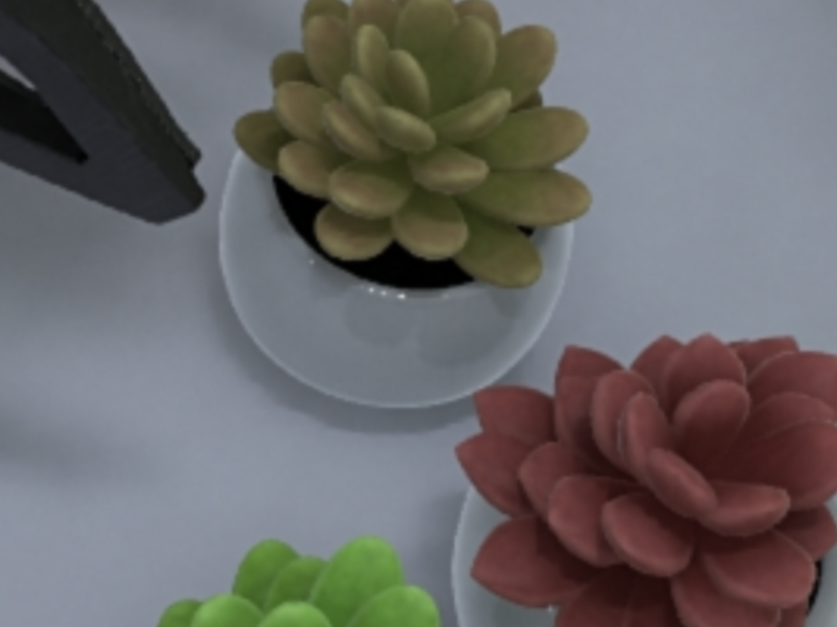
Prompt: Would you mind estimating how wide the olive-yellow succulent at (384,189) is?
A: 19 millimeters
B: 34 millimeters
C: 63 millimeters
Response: C: 63 millimeters

